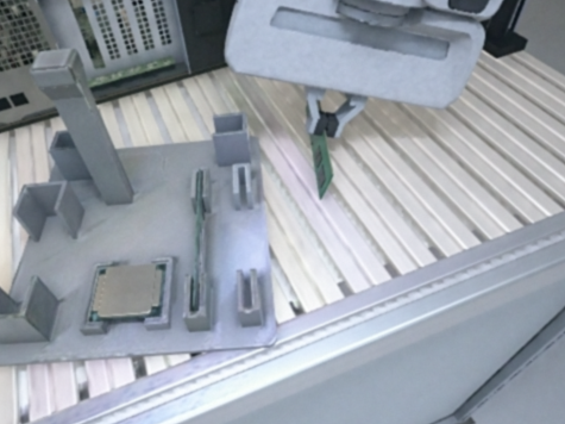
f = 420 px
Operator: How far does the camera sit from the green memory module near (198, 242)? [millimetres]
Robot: 320 mm
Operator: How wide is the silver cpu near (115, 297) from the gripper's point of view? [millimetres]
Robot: 52 mm
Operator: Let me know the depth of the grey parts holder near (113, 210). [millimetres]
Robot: 380 mm
